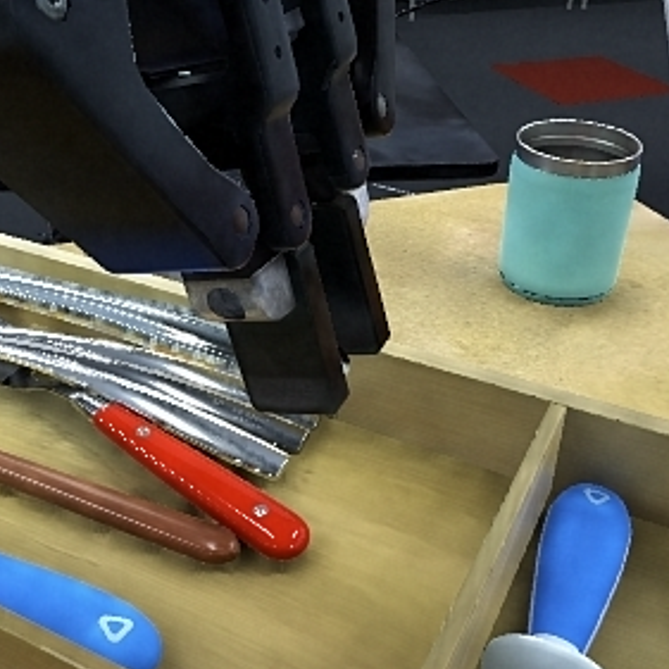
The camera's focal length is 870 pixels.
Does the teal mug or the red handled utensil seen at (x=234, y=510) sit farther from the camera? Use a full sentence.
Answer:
Comparing how far the teal mug and the red handled utensil seen at (x=234, y=510) are from the camera, the farther is the teal mug.
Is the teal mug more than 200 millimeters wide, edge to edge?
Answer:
no
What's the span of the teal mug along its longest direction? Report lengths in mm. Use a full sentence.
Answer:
The estimate for the length of the teal mug is 141 millimeters.
